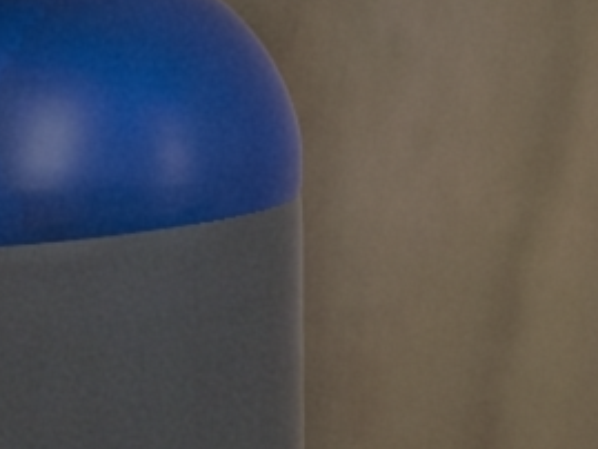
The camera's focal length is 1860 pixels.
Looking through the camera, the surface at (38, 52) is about 11.0 centimetres away.
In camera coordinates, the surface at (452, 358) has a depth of 15.0 centimetres.
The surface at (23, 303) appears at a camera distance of 11.0 centimetres.
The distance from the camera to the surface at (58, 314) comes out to 11.0 centimetres.
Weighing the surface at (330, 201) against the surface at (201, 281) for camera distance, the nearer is the surface at (201, 281).
